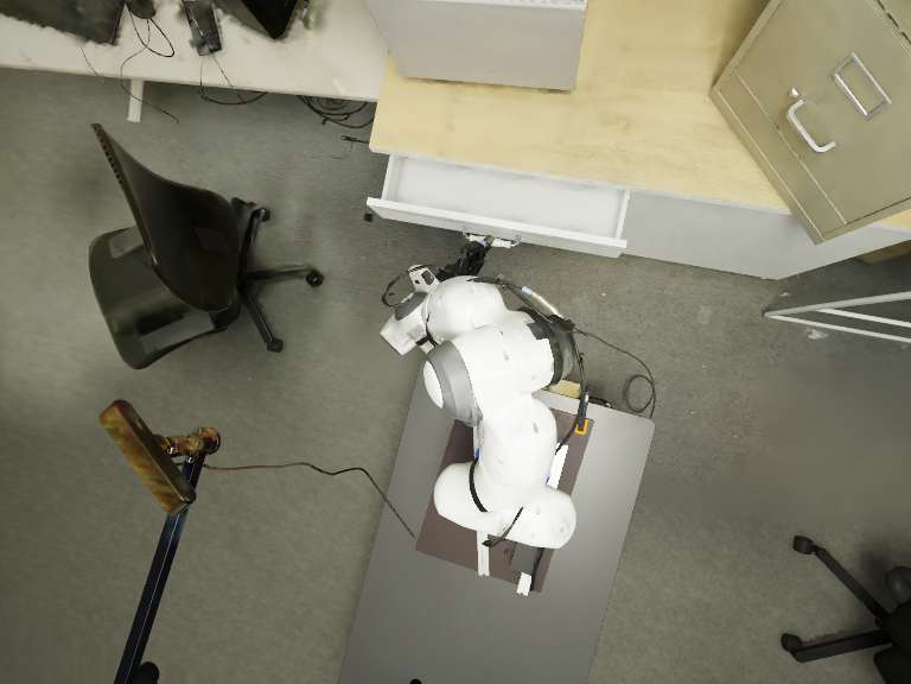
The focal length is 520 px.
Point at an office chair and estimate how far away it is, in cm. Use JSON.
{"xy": [160, 277], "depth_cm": 128.1}
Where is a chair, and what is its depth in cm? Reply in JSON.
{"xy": [897, 632], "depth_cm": 139.9}
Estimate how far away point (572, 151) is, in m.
1.137
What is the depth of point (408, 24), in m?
0.951
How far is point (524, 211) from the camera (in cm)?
128.6
